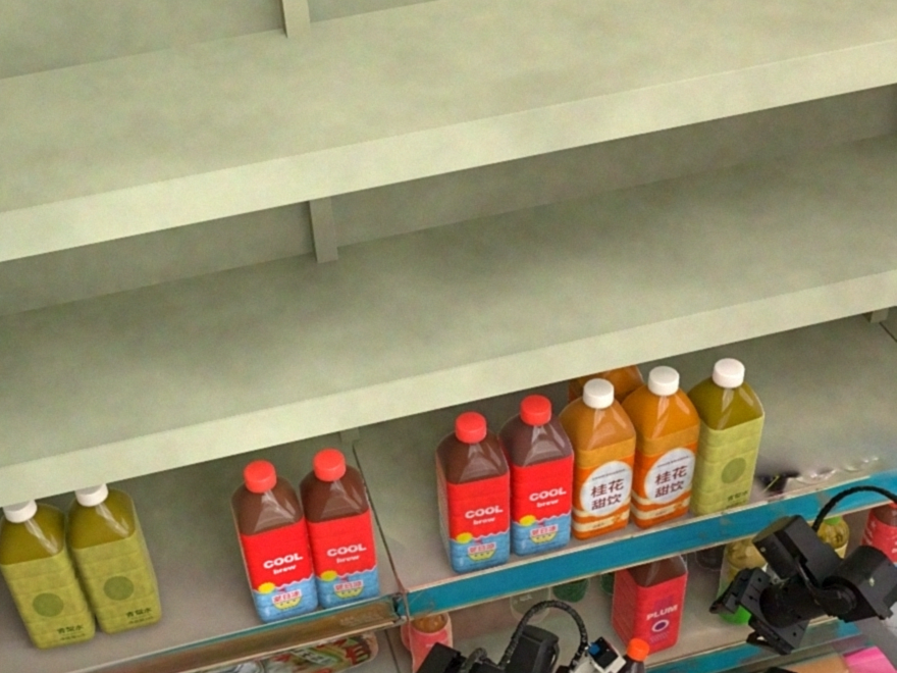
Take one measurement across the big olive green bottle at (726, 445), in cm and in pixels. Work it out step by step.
Physical size ≈ 8.5 cm
Opposite edges: (697, 446), (759, 445)
Apparent size = √((759 − 697)² + (446 − 445)²) = 62 px
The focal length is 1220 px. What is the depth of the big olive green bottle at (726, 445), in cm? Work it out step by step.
Depth = focal length × physical size / apparent size = 1220 × 8.5 / 62 = 167.3 cm
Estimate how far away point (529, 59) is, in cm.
137.1
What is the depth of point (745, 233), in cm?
165.5
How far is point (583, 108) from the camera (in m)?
1.29
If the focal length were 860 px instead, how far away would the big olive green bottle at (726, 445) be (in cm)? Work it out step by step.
Depth = focal length × physical size / apparent size = 860 × 8.5 / 62 = 117.9 cm
